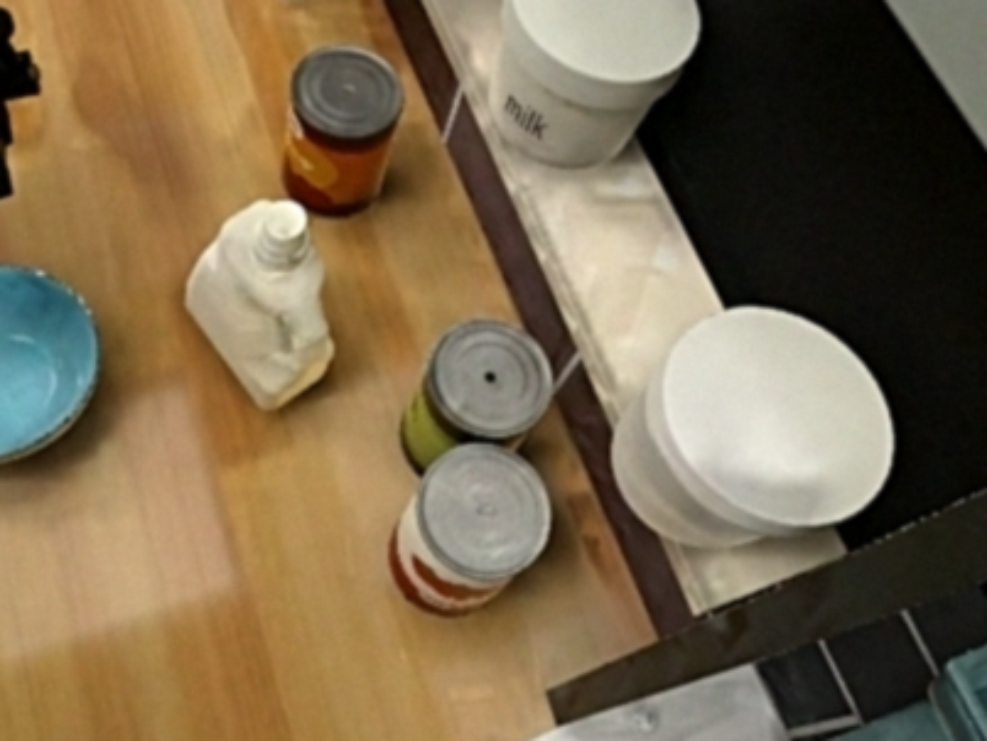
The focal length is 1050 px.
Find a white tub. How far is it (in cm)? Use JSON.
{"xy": [742, 442], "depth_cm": 22.8}
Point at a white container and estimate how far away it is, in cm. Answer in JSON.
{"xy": [597, 33], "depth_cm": 27.9}
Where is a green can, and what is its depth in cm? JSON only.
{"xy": [502, 401], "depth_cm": 35.2}
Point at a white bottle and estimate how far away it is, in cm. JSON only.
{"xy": [222, 293], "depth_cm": 36.3}
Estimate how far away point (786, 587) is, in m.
0.223
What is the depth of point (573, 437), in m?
0.416
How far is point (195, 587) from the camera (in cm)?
36.0
